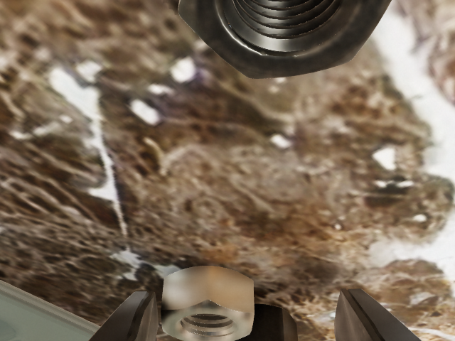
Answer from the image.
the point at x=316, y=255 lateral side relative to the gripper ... Right
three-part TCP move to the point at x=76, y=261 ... Left by 39 millimetres, then up by 10 millimetres, then forward by 7 millimetres
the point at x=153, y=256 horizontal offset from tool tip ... Left by 21 millimetres
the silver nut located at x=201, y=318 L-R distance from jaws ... Left by 11 millimetres
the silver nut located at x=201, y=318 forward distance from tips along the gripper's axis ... 8 millimetres
